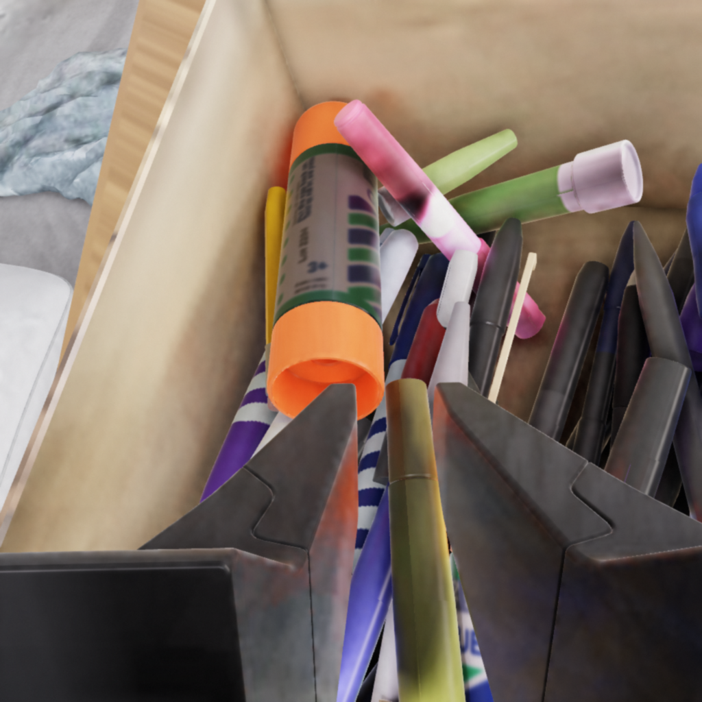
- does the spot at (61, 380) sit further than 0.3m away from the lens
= No.
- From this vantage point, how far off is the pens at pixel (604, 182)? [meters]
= 0.181
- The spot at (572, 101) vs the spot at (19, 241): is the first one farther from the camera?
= No.
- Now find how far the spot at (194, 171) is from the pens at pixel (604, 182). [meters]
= 0.106
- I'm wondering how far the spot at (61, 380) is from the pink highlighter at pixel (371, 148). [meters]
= 0.097
